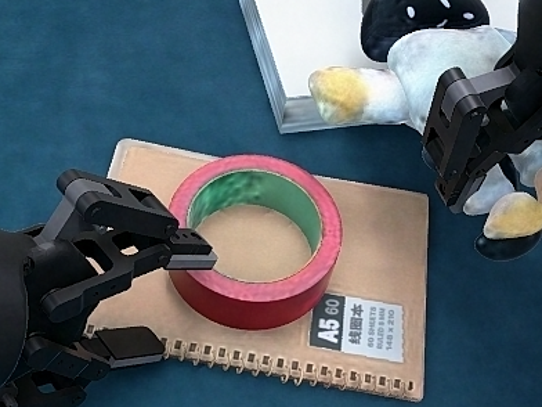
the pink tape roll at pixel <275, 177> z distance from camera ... 519 millimeters
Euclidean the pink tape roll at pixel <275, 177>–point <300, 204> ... 23 millimeters
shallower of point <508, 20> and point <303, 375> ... Point <303, 375>
